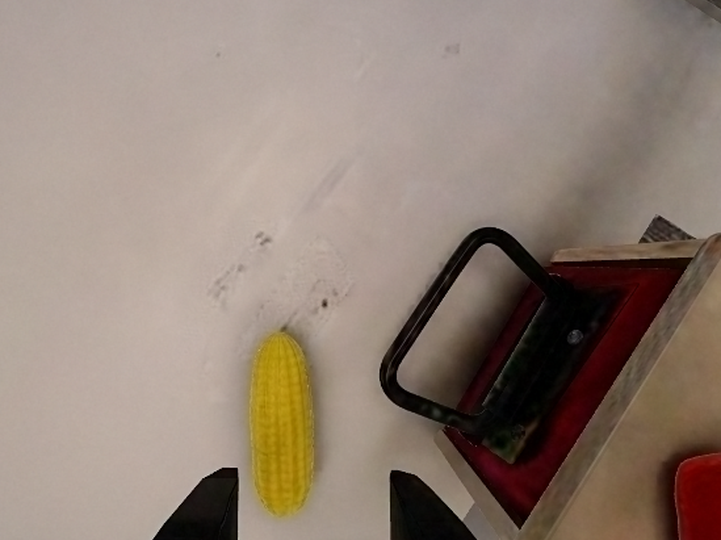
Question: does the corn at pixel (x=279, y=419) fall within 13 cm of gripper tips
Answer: Yes

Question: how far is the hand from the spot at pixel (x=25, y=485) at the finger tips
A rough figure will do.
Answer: 20 cm

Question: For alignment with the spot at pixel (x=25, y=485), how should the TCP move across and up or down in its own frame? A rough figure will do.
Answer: Left 17 cm, down 5 cm

